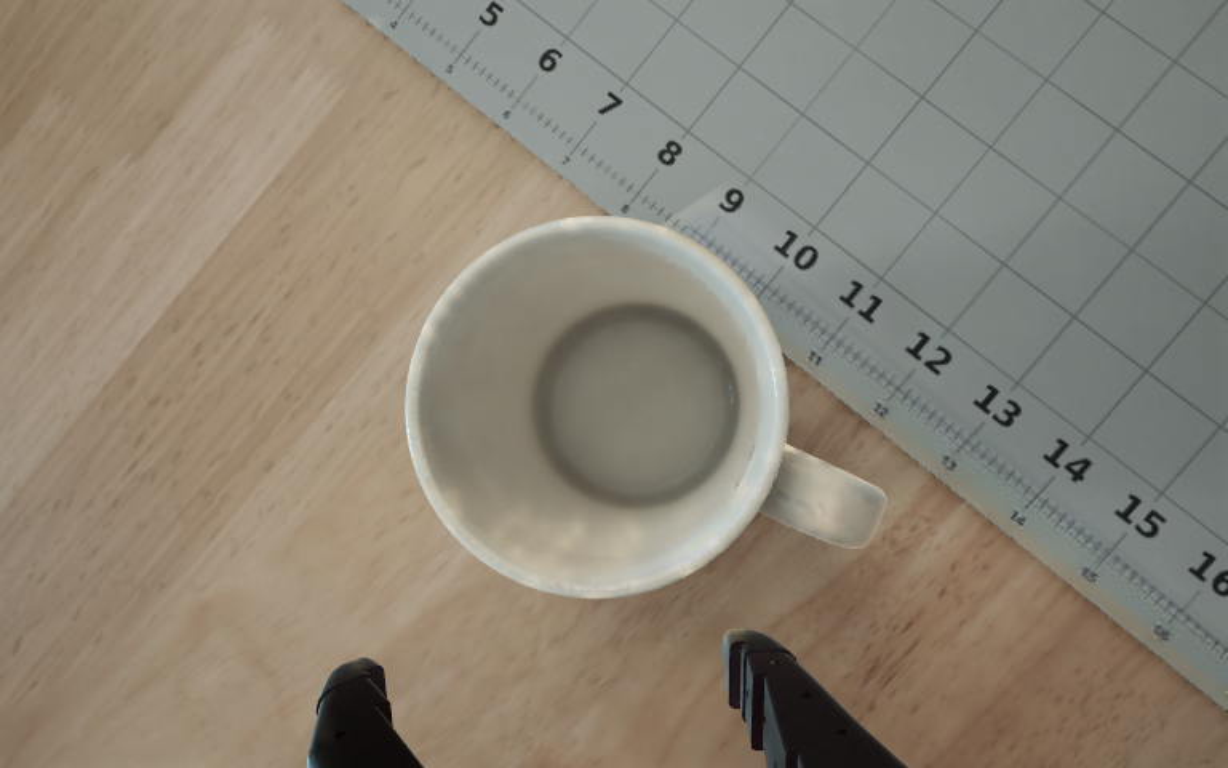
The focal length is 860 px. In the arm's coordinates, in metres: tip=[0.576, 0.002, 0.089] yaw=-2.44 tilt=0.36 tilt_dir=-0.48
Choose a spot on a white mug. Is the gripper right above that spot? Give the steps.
White mug: at (587, 461)
Going straight down, the gripper lands at: (689, 549)
Error right in the image ≈ -0.031 m
Error up in the image ≈ 0.028 m
Image right, in the arm's axes = (cos(yaw), sin(yaw)) = (cos(-2.44), sin(-2.44)) = (-0.764, -0.645)
Image up, in the arm's axes = (-sin(yaw), cos(yaw)) = (0.645, -0.764)
Move = error right × image right + error up × image up = -0.031 × (-0.764, -0.645) + 0.028 × (0.645, -0.764) = (0.042, -0.001) m
Goal = tip + move = (0.576, 0.002) + (0.042, -0.001) = (0.618, 0.001) m
Distance to move = √(0.042² + (-0.001)²) = 0.042 m
Lined up (within 0.02 m)? 0.042 ≥ 0.02, so no
